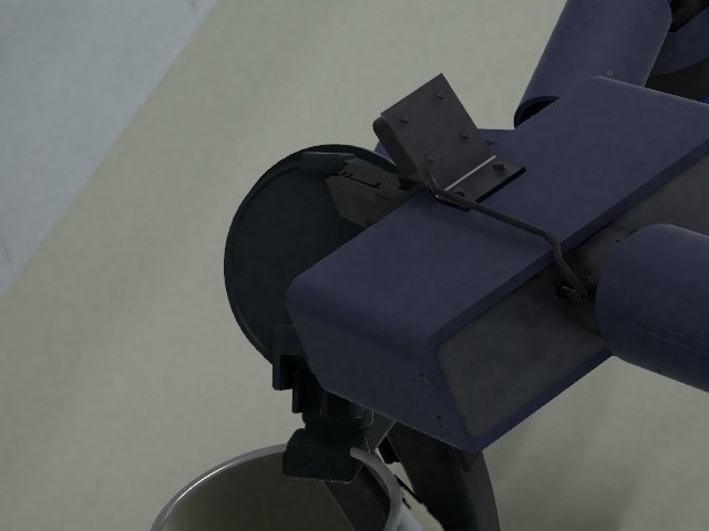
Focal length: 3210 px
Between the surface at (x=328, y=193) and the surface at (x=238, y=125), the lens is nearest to the surface at (x=328, y=193).
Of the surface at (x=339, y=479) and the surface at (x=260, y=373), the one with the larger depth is the surface at (x=260, y=373).
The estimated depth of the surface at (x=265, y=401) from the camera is 1.6m.
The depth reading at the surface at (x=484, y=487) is 1.3m.
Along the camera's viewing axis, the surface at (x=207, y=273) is 1.7m out.
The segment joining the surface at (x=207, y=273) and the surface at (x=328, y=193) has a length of 0.5m.
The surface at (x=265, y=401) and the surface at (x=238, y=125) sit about 0.3m from each other.
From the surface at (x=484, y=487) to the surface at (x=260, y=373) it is 0.3m.
